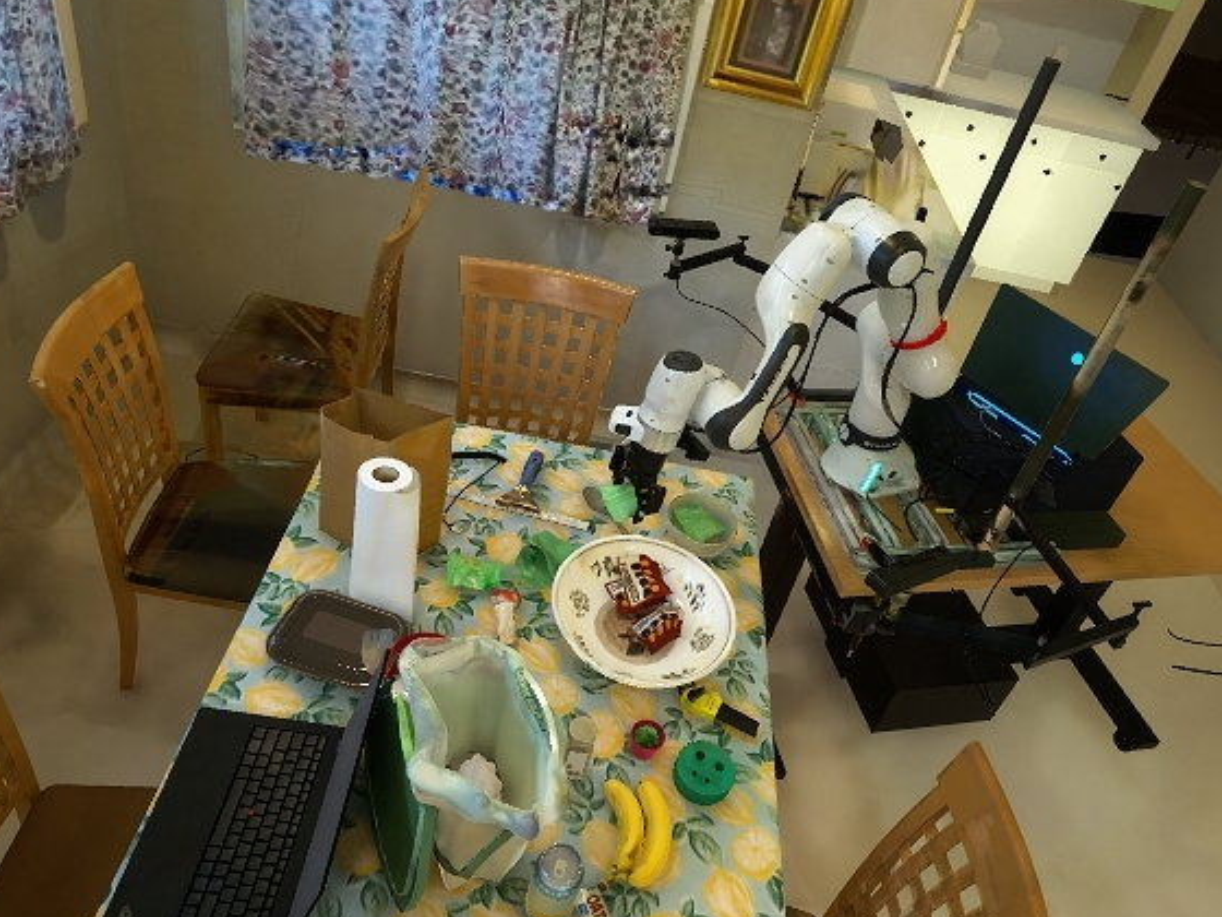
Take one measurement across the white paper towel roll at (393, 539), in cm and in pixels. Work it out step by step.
Real size ≈ 10.8 cm
Edges: (353, 537), (418, 541)
Size in pixels = √((418 - 353)² + (541 - 537)²) = 65 px
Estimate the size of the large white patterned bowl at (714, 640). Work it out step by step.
Real size ≈ 33.1 cm
Edges: (552, 611), (735, 611)
Size in pixels = 735 - 552 = 183 px
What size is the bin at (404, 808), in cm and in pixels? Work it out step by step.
Real size ≈ 30.3 cm
Edges: (451, 637), (477, 877)
Size in pixels = √((477 - 451)² + (877 - 637)²) = 241 px
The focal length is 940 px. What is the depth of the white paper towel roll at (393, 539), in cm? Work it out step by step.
Depth = focal length × real size / size in pixels = 940 × 10.8 / 65 = 156.2 cm
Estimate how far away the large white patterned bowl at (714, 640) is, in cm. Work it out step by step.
Depth = focal length × real size / size in pixels = 940 × 33.1 / 183 = 170.0 cm
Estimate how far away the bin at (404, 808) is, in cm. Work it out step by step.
Depth = focal length × real size / size in pixels = 940 × 30.3 / 241 = 118.2 cm
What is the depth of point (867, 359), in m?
1.917
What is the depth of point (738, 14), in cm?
242.1
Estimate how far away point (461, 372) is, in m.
2.318
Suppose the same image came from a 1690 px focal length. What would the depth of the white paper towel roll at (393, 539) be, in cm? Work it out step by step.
Depth = focal length × real size / size in pixels = 1690 × 10.8 / 65 = 280.8 cm
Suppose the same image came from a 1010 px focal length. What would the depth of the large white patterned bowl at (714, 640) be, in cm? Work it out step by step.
Depth = focal length × real size / size in pixels = 1010 × 33.1 / 183 = 182.7 cm
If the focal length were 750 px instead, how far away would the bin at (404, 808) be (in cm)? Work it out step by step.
Depth = focal length × real size / size in pixels = 750 × 30.3 / 241 = 94.3 cm
